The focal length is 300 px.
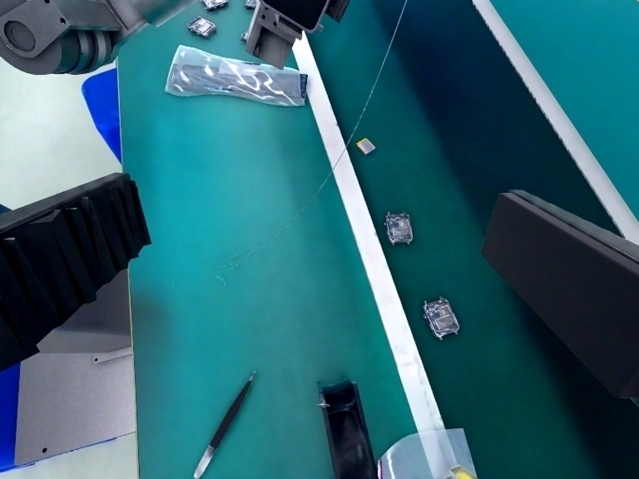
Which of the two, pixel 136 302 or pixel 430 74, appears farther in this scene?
pixel 430 74

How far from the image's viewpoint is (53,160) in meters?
1.368

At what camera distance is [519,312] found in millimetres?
461

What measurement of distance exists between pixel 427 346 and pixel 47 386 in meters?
0.836

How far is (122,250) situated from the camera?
7.5 cm

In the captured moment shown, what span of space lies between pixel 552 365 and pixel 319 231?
392 mm

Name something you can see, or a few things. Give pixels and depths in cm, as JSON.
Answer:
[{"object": "black tweezers", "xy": [218, 437], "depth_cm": 38.7}, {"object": "watch module", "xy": [395, 223], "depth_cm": 49.7}, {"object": "electronic module", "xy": [435, 315], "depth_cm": 44.8}]

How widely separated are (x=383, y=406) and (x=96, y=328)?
46.6 centimetres

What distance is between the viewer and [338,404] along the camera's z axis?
319 millimetres

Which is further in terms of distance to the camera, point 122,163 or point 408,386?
point 122,163

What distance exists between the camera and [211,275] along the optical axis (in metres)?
0.463

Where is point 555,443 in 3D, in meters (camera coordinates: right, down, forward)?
(0.313, 0.271, 0.403)

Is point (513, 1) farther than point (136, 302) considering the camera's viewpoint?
Yes

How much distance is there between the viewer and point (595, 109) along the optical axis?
602 mm

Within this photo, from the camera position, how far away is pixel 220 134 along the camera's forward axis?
1.815 feet

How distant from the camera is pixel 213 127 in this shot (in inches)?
21.96

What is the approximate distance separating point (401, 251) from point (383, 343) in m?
0.145

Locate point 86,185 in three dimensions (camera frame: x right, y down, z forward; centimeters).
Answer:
(-5.4, -1.3, 7.0)
